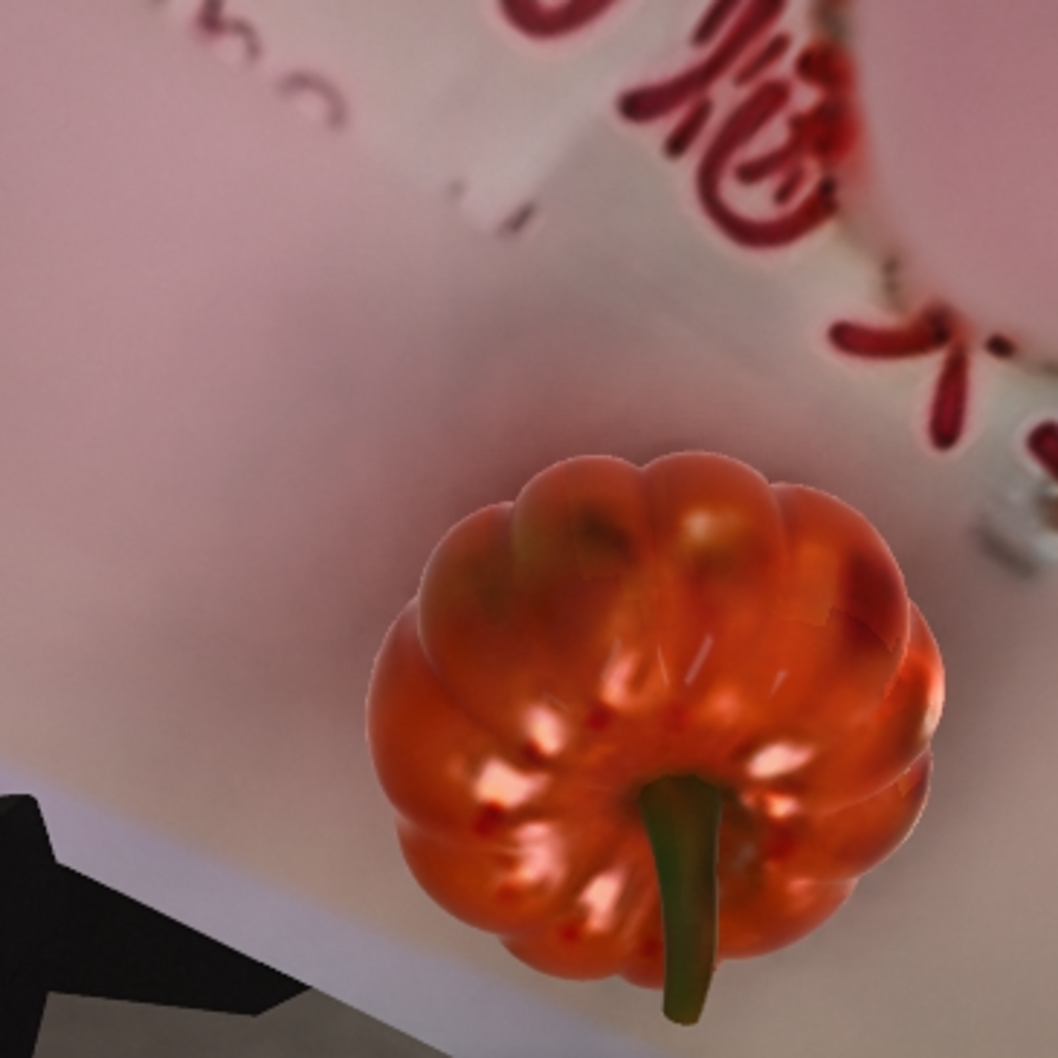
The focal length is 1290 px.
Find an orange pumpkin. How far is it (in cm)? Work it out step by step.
Location: (711, 772)
Endpoints: (503, 944), (808, 487)
Span in the image = √((808 − 503)² + (944 − 487)²) = 549 px
Real span ≈ 8.1 cm
Depth = focal length × real span / span in the image = 1290 × 8.1 / 549 = 19.0 cm
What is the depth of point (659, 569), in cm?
17.1
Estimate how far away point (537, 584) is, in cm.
17.2
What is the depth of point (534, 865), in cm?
18.2
